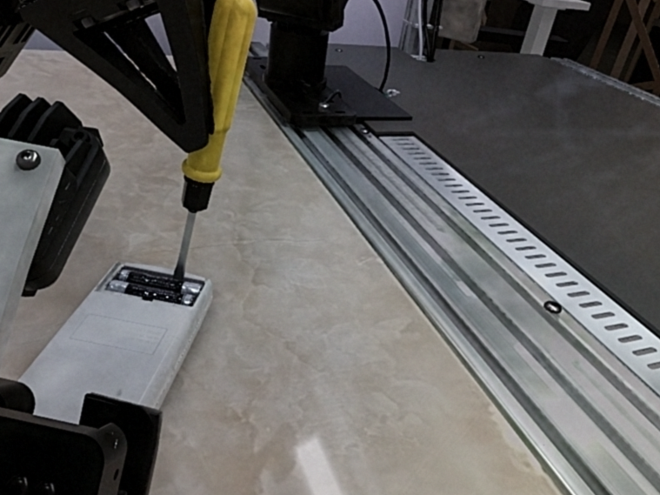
For this image, determine the depth of the yellow screwdriver at pixel x=222, y=63. [cm]
Answer:
24 cm
Distance from the yellow screwdriver at pixel x=222, y=63 to the surface at x=266, y=297, in cm?
Answer:
14 cm
Say how far the battery at pixel x=165, y=294 is from the surface at x=507, y=149. [cm]
Answer:
41 cm
I'm trying to tell which is farther from the camera, the surface at x=507, y=149 or the battery at pixel x=165, y=294.
Answer:
The surface at x=507, y=149
I'd like the distance from the camera to the surface at x=0, y=204. [cm]
Answer:
13 cm
distance from camera to the surface at x=52, y=82, in cm?
Answer:
56 cm
distance the surface at x=230, y=43 and the surface at x=596, y=272
[cm]
Answer:
29 cm
